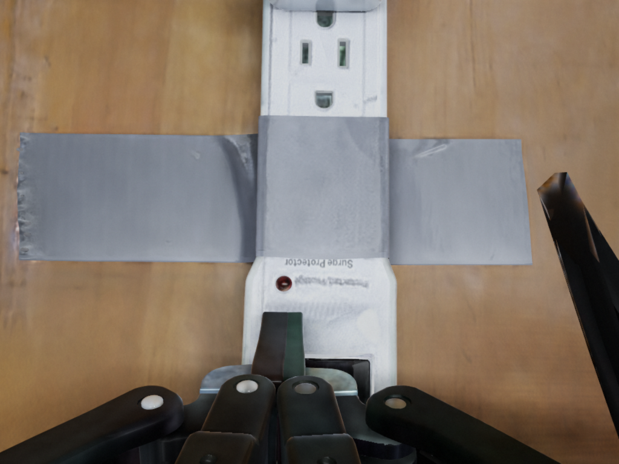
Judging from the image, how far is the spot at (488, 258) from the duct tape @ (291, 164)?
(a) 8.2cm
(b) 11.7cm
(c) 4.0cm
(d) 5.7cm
a
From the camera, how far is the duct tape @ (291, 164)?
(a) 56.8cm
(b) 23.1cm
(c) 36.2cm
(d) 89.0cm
b
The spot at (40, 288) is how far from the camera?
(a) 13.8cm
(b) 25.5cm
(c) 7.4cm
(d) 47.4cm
b
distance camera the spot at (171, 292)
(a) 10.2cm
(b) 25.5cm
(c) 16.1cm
b
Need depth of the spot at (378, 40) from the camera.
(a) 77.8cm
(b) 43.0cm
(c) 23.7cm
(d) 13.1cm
c
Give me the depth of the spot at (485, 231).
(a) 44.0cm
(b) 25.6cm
b
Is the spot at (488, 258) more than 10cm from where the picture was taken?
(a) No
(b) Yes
b
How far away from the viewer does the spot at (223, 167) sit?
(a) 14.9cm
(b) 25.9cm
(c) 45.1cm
b
